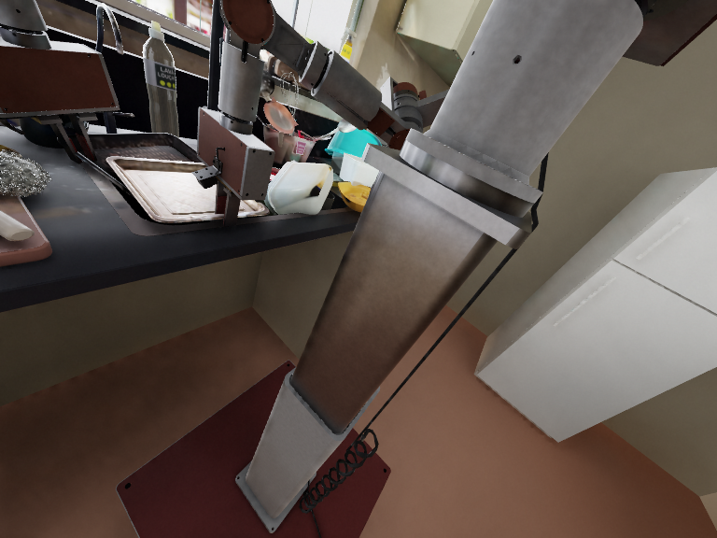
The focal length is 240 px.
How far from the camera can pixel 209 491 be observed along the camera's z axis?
26.86 inches

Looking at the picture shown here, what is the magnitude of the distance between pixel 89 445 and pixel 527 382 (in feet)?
7.275

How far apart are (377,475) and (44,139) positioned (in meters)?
1.235

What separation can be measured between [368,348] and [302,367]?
0.500ft

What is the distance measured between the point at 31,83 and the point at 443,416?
1.926 m

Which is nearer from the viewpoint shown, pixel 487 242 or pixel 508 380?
pixel 487 242

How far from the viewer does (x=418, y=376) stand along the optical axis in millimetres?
1667

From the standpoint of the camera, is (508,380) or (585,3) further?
(508,380)

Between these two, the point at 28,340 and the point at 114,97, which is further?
the point at 28,340

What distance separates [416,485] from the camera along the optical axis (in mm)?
1159

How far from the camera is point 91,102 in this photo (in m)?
0.416

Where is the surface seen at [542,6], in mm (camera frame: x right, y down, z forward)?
(113, -161, 149)

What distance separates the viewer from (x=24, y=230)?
0.898ft

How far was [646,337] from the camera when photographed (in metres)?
1.233

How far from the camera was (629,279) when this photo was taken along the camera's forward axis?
1214 millimetres

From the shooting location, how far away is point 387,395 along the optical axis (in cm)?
146.9

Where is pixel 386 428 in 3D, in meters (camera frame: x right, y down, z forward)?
(0.154, 0.859, 1.315)
